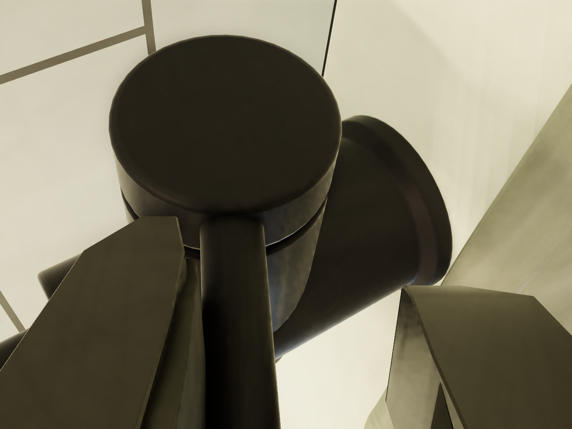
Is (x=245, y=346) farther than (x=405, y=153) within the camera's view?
No

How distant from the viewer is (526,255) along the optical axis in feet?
0.324

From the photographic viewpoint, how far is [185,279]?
0.065 m

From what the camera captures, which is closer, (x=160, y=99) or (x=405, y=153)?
(x=160, y=99)

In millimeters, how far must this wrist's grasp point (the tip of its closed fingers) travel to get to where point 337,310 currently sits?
41

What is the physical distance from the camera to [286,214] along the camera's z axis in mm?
82

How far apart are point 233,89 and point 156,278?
34 mm

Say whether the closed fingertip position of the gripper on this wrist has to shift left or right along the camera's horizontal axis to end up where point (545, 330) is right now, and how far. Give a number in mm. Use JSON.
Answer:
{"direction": "right", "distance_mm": 21}

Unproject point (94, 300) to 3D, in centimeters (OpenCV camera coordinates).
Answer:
(-1.6, 0.7, 5.9)

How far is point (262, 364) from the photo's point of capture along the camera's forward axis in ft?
0.230

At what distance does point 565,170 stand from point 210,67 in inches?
1.82

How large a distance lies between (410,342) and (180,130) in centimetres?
3.7

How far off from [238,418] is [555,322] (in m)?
0.031

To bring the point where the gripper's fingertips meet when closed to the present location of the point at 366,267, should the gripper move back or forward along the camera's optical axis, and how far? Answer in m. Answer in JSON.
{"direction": "forward", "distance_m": 0.039}

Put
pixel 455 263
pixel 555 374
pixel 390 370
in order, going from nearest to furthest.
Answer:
pixel 555 374 → pixel 390 370 → pixel 455 263

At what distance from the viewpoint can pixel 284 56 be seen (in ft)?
0.300

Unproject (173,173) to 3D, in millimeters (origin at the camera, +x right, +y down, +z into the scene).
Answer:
(-13, -5, 80)

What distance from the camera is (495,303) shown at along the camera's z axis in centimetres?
6.7

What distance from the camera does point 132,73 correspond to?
8.8cm

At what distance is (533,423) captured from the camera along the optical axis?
5.1 cm

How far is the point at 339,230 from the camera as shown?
116mm

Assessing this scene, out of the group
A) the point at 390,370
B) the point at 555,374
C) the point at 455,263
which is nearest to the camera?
the point at 555,374

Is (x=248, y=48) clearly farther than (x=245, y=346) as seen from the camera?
Yes

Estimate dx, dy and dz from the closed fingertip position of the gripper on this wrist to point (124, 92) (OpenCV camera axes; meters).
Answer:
(-0.022, -0.026, 0.006)

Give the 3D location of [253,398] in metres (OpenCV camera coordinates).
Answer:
(-0.003, 0.018, 0.067)

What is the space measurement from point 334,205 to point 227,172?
0.040 meters
